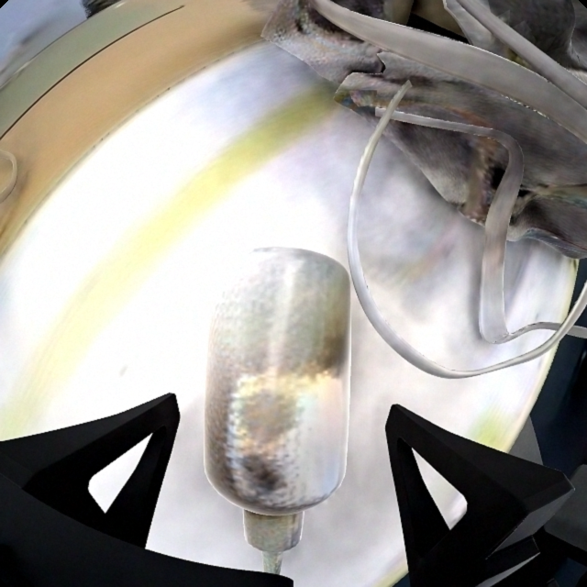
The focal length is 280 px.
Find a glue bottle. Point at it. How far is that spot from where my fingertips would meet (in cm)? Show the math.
Where the fingertips would meet: pixel (282, 415), depth ≈ 10.7 cm
Glue bottle: pixel (289, 438), depth ≈ 8.2 cm
Ahead = object depth - fingertip depth = 8.2 - 10.7 = -2.5 cm
Right of the fingertips ≈ 0.3 cm
Down from the fingertips ≈ -0.3 cm
Straight-line distance = √(ahead² + right² + down²) = √((-2.5)² + 0.3² + (-0.3)²) = 2.5 cm
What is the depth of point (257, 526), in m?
0.087
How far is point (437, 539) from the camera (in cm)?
6.1
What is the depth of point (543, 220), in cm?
14.5
